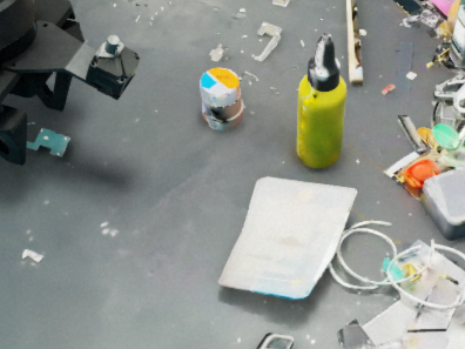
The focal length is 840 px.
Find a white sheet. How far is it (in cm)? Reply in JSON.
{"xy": [305, 246], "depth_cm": 57.7}
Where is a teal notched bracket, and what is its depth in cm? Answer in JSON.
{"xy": [48, 141], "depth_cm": 65.6}
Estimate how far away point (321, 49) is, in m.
0.57
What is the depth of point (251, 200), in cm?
60.8
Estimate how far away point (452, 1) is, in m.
0.77
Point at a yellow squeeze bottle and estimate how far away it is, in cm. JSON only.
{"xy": [316, 135], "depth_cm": 62.4}
